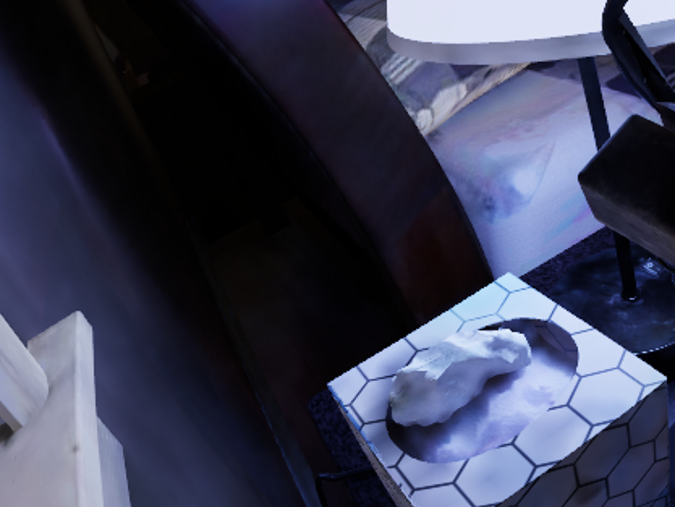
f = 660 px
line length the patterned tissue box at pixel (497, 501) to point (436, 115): 68.9cm.
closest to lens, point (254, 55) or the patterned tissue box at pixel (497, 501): The patterned tissue box at pixel (497, 501).
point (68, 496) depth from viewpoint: 21.6cm.
